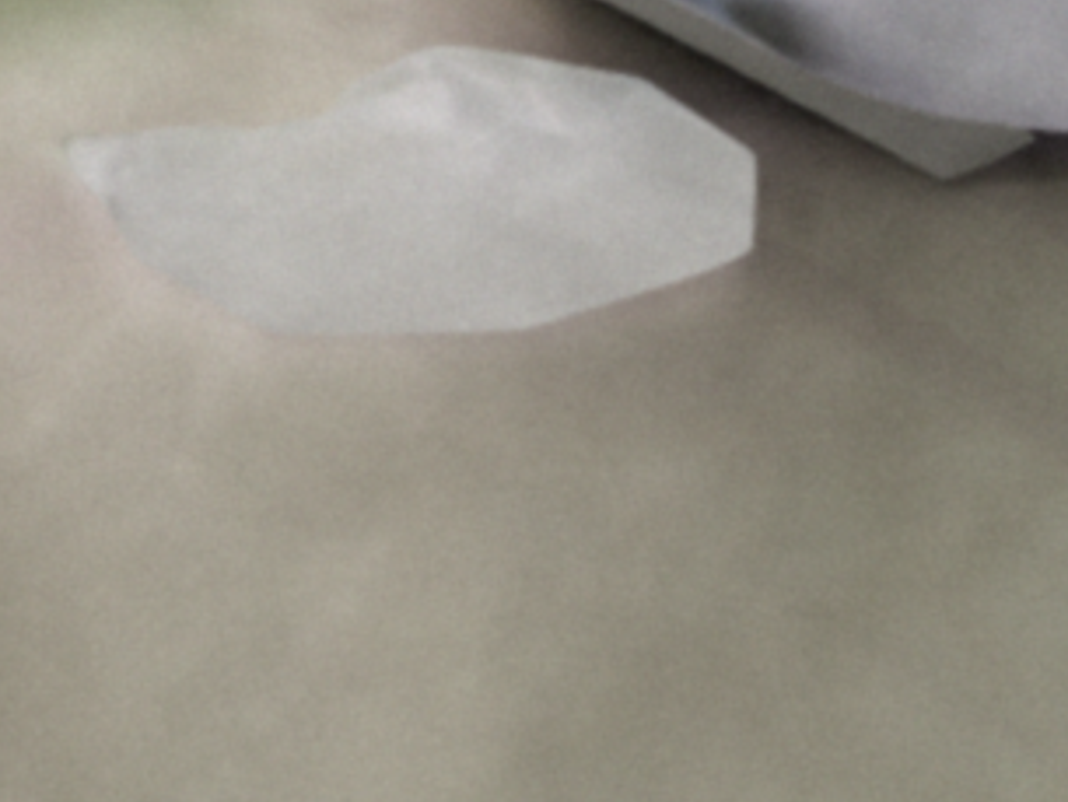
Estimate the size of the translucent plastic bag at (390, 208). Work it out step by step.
Real size ≈ 14.4 cm
Edges: (154, 266), (721, 129)
Size in the image = √((721 - 154)² + (266 - 129)²) = 583 px
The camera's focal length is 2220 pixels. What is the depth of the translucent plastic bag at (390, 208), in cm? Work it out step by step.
Depth = focal length × real size / size in the image = 2220 × 14.4 / 583 = 54.8 cm
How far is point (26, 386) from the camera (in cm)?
49.3
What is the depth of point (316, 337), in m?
0.504
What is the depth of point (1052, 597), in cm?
45.0
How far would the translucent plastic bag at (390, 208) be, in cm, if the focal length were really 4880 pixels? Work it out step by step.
Depth = focal length × real size / size in the image = 4880 × 14.4 / 583 = 120.5 cm
